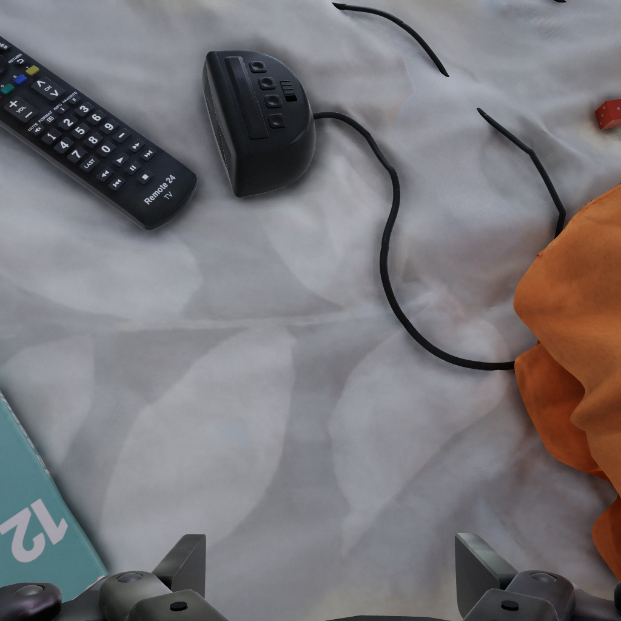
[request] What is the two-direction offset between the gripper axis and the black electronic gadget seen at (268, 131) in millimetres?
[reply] 32 millimeters left, 211 millimeters up
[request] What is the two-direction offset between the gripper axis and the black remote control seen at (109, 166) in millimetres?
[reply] 134 millimeters left, 189 millimeters up
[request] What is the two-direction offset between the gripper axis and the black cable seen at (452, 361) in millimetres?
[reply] 78 millimeters right, 66 millimeters up
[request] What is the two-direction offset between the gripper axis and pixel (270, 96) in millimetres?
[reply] 32 millimeters left, 237 millimeters up
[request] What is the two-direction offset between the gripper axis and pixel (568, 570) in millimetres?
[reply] 133 millimeters right, 47 millimeters down
